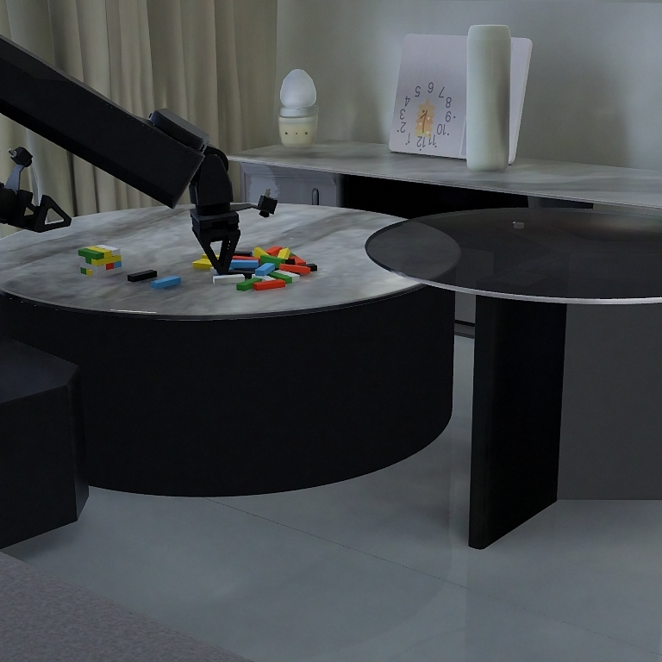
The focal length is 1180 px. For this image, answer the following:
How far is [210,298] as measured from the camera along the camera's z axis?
1876 millimetres

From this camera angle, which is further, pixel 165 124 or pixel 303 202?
pixel 303 202

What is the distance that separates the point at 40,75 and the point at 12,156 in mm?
623

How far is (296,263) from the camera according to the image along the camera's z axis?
206.4cm

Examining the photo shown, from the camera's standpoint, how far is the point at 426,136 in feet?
9.86

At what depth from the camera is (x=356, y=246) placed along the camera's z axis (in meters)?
2.22

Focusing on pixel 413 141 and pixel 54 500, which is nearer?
pixel 54 500

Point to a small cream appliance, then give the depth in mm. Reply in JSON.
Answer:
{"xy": [297, 85], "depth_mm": 3121}

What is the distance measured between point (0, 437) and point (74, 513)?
0.18m

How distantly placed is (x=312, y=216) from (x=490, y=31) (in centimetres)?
60.7

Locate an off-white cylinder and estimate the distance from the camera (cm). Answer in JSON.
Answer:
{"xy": [496, 148], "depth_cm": 273.3}

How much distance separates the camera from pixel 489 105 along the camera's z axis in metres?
2.70

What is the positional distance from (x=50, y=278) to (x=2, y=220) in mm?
205

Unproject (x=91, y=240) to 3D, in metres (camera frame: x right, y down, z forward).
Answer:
(-0.463, -0.176, 2.290)

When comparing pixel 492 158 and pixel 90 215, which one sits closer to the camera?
pixel 90 215

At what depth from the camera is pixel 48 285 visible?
1958mm

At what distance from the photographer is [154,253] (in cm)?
217.5

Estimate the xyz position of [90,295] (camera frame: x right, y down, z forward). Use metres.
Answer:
(-0.385, -0.057, 1.899)

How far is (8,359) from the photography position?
1.77m
